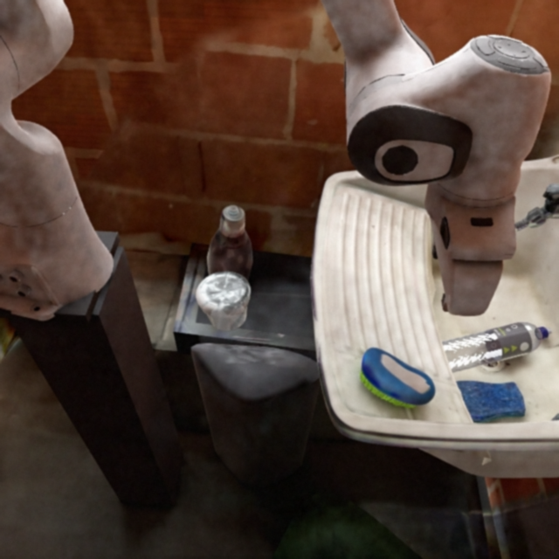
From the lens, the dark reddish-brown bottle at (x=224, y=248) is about 107.5 cm away.
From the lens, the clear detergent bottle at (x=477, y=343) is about 94.4 cm away.
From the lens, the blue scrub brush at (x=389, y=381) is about 67.4 cm away.
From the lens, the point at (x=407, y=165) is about 47.3 cm away.
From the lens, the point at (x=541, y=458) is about 74.1 cm away.
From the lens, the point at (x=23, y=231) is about 64.6 cm away.
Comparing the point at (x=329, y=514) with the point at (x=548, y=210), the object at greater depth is the point at (x=329, y=514).
